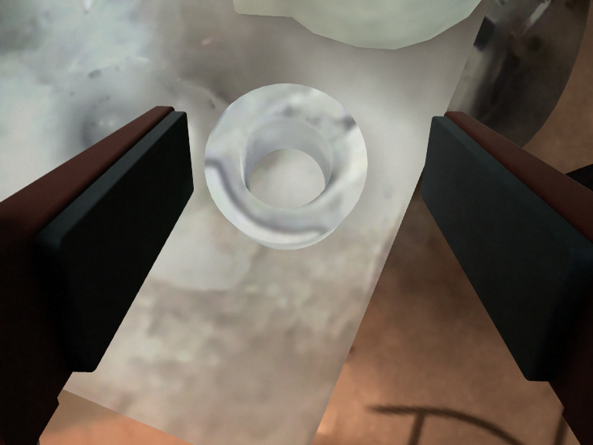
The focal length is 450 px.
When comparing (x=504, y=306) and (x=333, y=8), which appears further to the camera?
(x=333, y=8)

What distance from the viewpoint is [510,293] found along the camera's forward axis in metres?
0.062

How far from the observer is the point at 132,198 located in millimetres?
69

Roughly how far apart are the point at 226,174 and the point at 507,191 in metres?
0.062

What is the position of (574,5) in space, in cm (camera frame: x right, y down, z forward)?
(26.2, -20.5, 42.6)

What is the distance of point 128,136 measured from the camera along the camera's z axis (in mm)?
80

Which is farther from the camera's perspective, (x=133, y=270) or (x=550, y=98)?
(x=550, y=98)

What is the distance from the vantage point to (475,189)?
0.246 feet

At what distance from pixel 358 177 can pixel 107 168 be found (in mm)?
57

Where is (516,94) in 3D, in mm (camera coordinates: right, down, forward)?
(199, -116, 410)

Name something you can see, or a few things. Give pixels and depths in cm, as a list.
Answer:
- bushing (345, 160): 10.5 cm

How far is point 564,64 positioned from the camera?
422 millimetres

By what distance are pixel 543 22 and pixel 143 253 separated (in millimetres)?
467

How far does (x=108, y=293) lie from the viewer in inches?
2.40

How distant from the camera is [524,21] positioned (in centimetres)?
41.6

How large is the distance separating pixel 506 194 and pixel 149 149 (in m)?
0.057

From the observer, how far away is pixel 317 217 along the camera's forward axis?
104 mm

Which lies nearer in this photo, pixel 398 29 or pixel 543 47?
pixel 398 29
